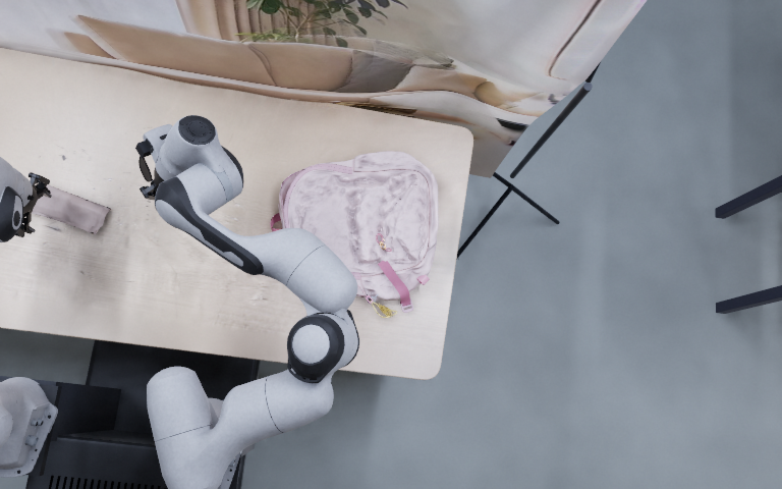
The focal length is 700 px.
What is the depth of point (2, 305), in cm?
170.6
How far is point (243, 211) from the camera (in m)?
1.824
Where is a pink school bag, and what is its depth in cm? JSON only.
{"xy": [394, 191], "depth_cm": 181.8}
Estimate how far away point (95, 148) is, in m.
1.819
